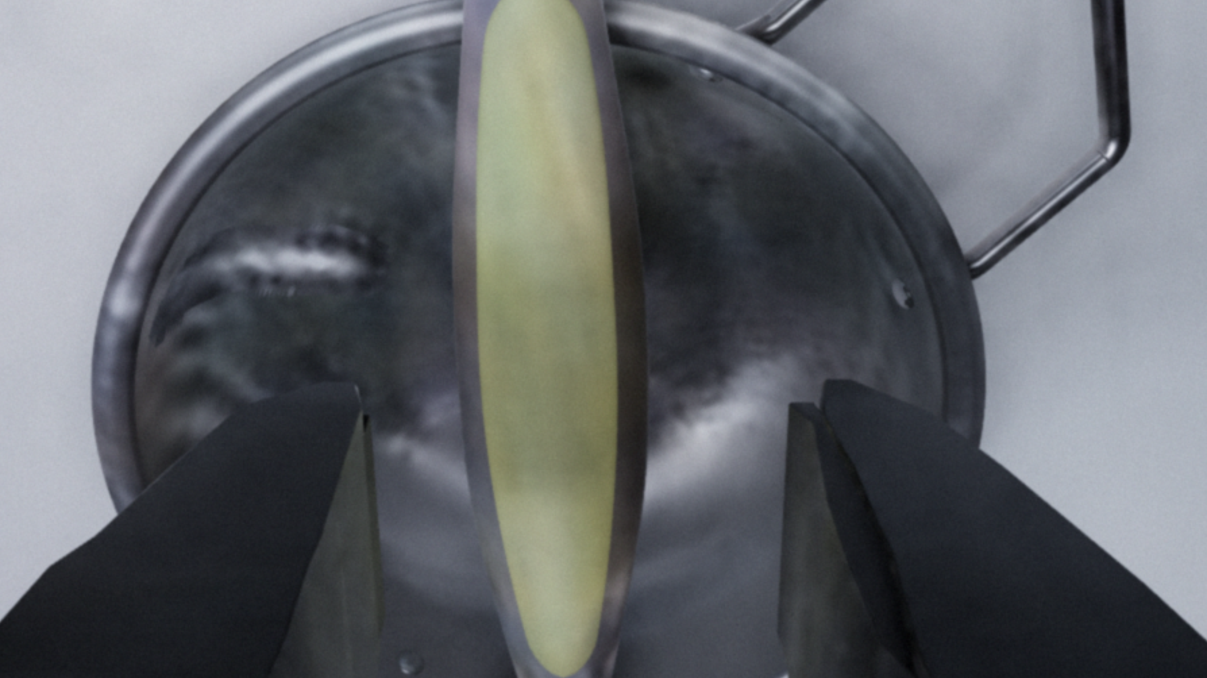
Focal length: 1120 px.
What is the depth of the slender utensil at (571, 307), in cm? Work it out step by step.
Real size ~ 1.9 cm
Endpoints: (453, 307), (646, 307)
Apparent size = 646 - 453 = 193 px
Depth = focal length * real size / apparent size = 1120 * 1.9 / 193 = 11.0 cm
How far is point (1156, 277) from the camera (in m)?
0.150
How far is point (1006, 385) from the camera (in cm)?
15.6
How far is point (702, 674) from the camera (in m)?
0.146
